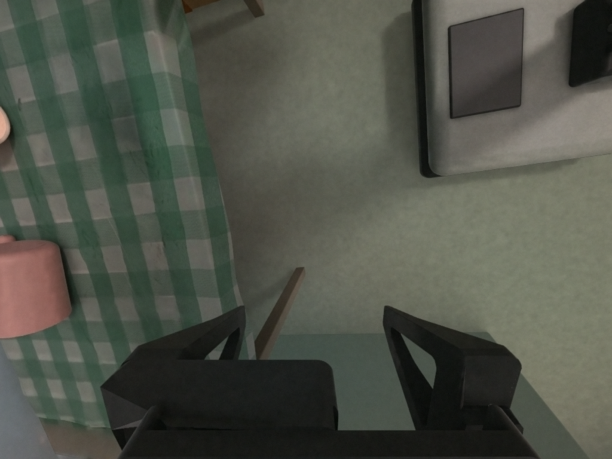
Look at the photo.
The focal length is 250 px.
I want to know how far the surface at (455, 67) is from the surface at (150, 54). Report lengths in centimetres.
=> 63.6 centimeters
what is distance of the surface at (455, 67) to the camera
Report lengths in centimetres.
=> 58.8 centimeters
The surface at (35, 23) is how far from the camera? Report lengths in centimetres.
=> 27.0 centimeters
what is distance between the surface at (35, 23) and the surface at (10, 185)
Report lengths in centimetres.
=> 19.8 centimeters
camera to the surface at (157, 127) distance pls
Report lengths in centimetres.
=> 27.3 centimeters
